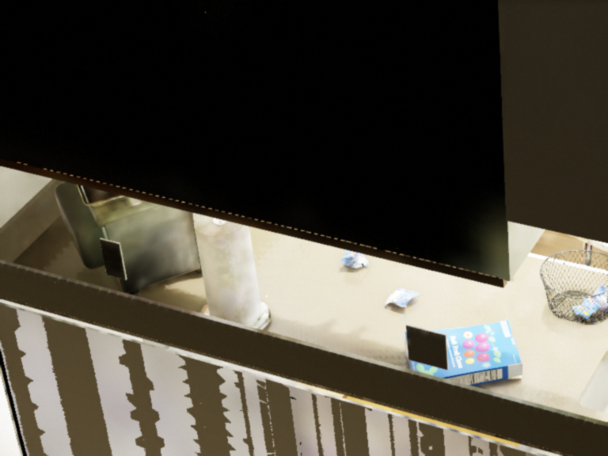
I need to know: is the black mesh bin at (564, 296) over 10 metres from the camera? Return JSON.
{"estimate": false}

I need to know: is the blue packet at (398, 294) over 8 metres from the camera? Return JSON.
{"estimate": false}

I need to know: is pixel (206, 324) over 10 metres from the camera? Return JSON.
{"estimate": false}

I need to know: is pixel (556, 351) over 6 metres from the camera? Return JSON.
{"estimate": false}

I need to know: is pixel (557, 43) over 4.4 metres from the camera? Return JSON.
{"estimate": false}

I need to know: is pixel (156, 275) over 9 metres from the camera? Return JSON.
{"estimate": false}

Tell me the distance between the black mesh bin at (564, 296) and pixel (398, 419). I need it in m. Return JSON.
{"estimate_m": 0.55}

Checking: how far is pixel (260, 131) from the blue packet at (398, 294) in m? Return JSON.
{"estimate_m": 0.77}

